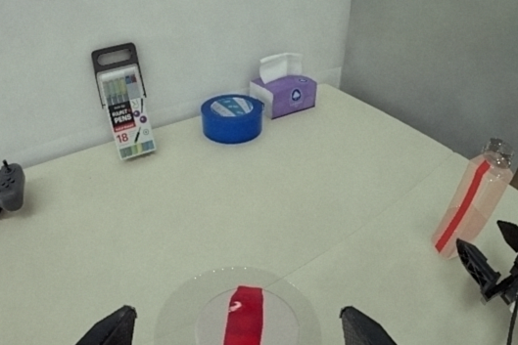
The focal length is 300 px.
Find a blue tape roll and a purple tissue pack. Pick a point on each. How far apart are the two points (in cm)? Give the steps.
Blue tape roll: pixel (226, 112), depth ≈ 61.1 cm
Purple tissue pack: pixel (293, 97), depth ≈ 62.5 cm
Difference across the image ≈ 14.4 cm
Depth difference = 62.5 - 61.1 = 1.4 cm
Total distance = √(difference across the image² + depth difference²) = √(14.4² + 1.4²) = 14.5 cm
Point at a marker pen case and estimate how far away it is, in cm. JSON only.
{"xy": [128, 119], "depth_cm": 47.3}
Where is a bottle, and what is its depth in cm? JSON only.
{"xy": [494, 158], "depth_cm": 23.8}
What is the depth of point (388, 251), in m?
0.329
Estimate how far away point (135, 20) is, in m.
0.474
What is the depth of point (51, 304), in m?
0.251
